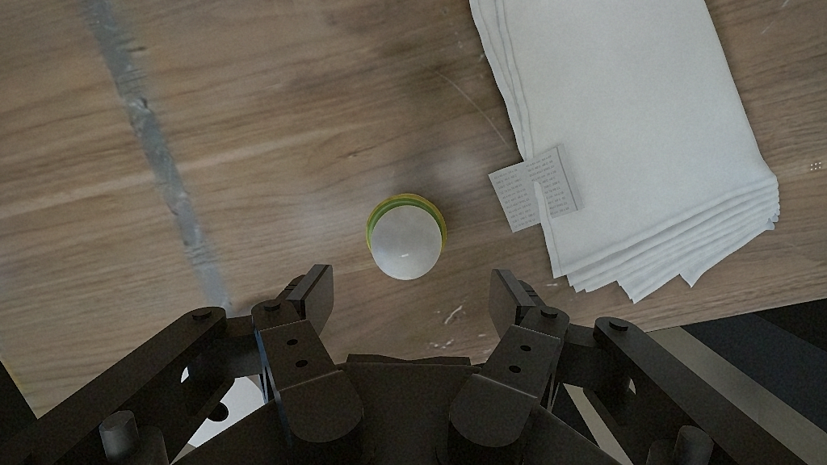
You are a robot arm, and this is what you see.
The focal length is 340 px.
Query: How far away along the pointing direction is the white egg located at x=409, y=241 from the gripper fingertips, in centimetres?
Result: 4.1
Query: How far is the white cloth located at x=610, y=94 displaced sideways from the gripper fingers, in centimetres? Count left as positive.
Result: -13.4
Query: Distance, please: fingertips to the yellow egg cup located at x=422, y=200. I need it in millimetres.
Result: 83
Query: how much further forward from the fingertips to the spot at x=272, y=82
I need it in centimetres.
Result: 11.7
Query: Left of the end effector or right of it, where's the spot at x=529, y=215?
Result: right
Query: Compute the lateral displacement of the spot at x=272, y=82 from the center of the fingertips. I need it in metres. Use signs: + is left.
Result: +0.100
